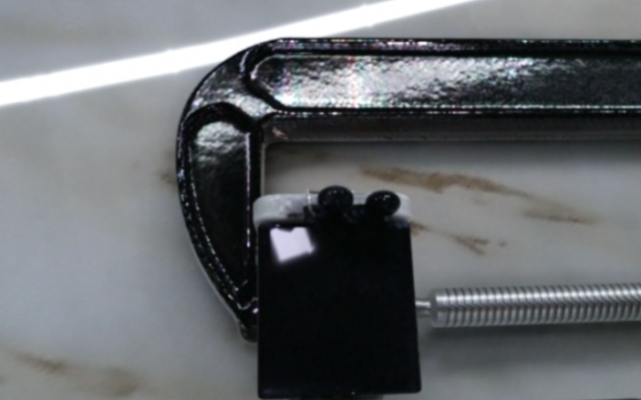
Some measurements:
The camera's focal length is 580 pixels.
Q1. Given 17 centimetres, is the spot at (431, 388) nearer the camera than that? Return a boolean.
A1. false

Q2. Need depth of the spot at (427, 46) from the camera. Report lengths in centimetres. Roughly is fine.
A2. 27 centimetres

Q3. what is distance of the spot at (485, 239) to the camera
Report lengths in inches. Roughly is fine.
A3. 10 inches

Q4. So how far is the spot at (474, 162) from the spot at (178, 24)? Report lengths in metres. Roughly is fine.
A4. 0.16 metres

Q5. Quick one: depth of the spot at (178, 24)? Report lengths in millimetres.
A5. 284 millimetres

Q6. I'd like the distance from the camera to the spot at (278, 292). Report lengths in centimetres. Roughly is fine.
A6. 16 centimetres

